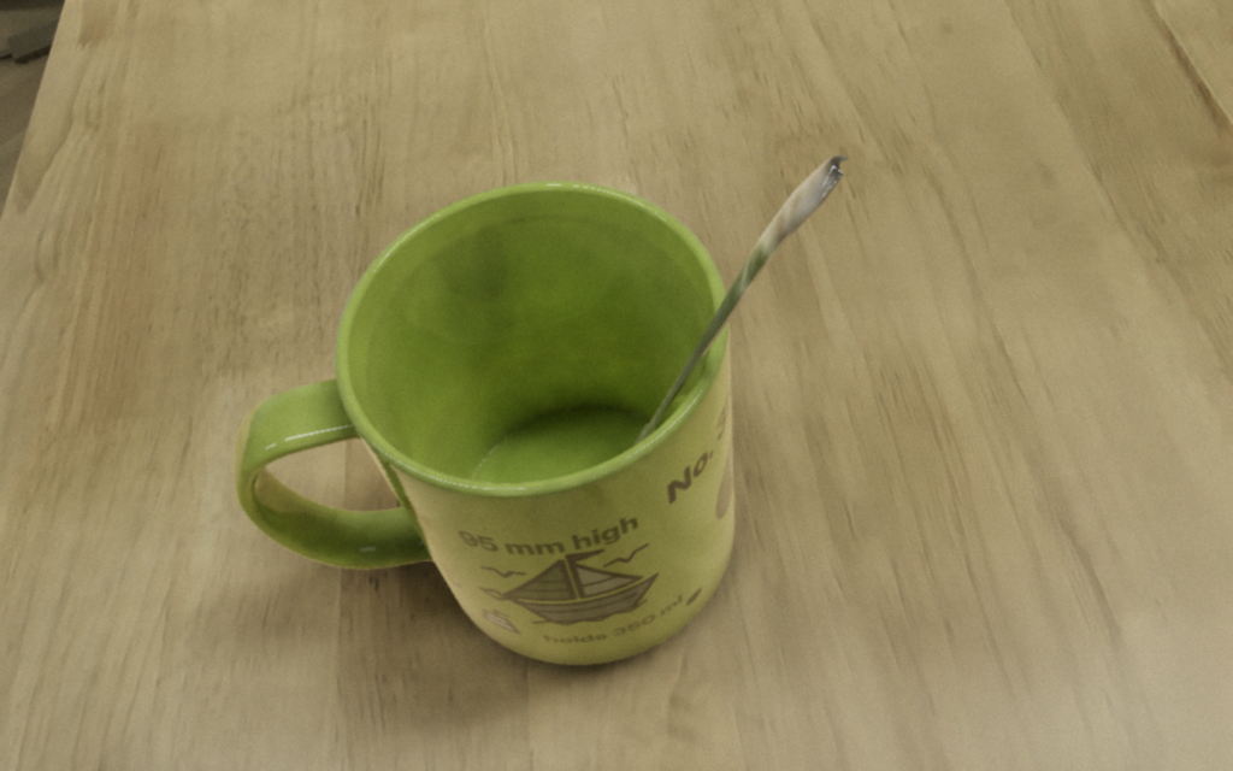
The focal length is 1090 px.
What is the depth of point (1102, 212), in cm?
35.6
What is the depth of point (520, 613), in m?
0.26
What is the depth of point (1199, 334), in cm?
32.5
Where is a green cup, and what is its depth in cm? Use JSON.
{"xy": [500, 429], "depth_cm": 32.1}
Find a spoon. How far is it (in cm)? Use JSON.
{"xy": [824, 184], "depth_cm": 16.3}
